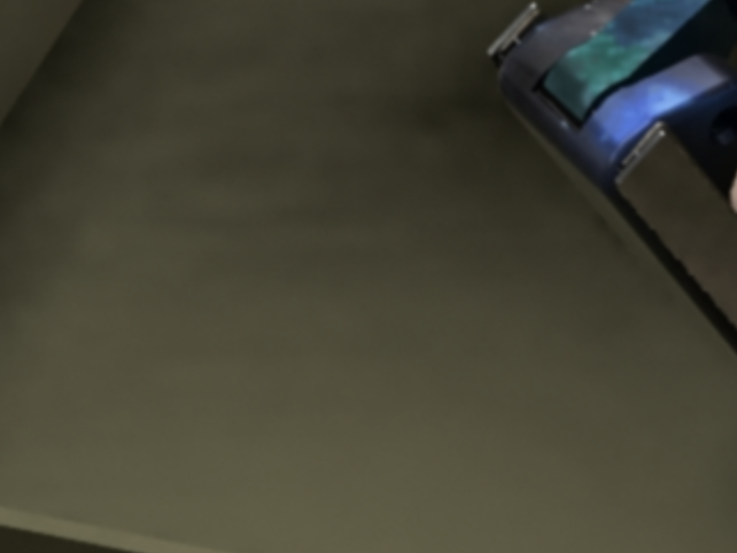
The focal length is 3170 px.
> the surface at (x=637, y=157) or the surface at (x=517, y=187) nearer to camera
surface at (x=637, y=157)
> If I'm looking through this camera, how far away is the surface at (x=377, y=478) in cm? Number only.
52.1
> What's the depth of the surface at (x=161, y=503) in this frame in cm? Number only.
52.4
> Next, the distance between the surface at (x=637, y=157) and the surface at (x=517, y=187). [cm] Number only.
17.4
> Depth estimate for the surface at (x=506, y=379), please. [cm] Number only.
53.3
> Give me the depth of the surface at (x=210, y=457). [cm] Number only.
53.0
> what is distance of the surface at (x=648, y=398) to the camera
[cm] Number only.
52.5
